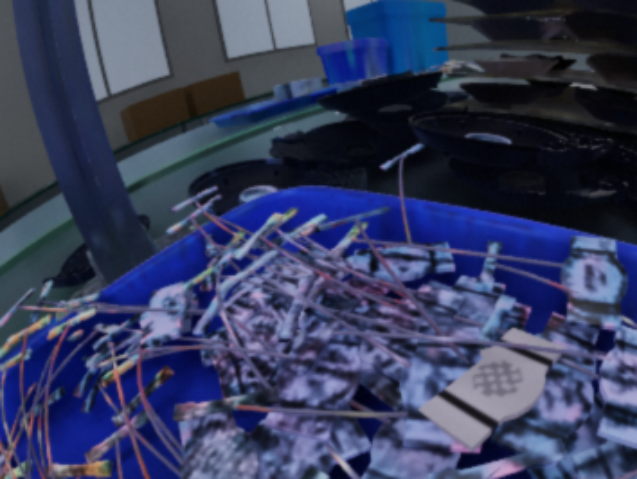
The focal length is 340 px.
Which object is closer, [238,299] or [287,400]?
[287,400]

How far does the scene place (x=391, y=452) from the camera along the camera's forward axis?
0.256 feet

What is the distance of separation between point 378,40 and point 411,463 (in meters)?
1.879

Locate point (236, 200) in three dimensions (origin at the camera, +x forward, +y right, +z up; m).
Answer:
(0.271, -0.066, 0.031)

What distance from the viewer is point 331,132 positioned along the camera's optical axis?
0.355 m

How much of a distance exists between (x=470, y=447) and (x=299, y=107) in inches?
41.15

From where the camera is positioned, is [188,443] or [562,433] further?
[188,443]

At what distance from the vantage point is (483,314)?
0.101m

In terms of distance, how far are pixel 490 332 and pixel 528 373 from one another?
0.021 meters

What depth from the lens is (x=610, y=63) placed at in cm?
19.7

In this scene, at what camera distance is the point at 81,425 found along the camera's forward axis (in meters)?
0.116

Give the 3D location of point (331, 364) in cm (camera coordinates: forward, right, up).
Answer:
(9.5, 0.3, -3.6)

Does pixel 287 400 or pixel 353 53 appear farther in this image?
pixel 353 53

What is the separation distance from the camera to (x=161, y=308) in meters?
0.135

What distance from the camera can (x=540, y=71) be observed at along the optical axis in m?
0.270

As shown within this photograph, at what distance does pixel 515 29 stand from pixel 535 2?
1.98 inches

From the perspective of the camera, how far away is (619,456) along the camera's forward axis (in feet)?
0.155

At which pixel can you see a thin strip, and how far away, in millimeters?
[215,407], 87 millimeters
